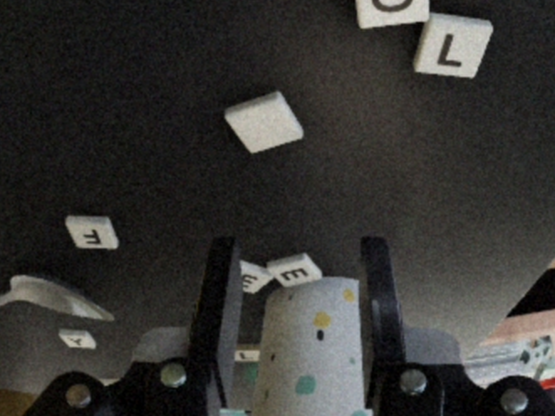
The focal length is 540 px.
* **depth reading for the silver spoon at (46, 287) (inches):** 10.4
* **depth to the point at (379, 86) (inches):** 6.3
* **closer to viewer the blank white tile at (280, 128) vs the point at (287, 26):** point at (287, 26)
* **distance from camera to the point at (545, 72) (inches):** 6.0
